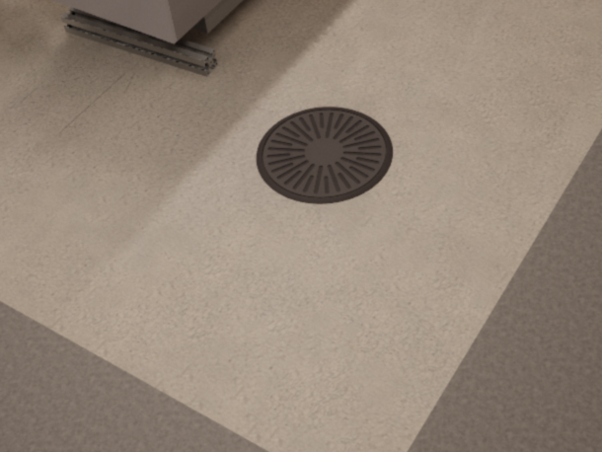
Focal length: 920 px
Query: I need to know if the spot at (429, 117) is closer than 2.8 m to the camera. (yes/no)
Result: Yes
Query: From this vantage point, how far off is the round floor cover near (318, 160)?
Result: 1.53 m
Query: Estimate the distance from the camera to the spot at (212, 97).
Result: 1.67 m
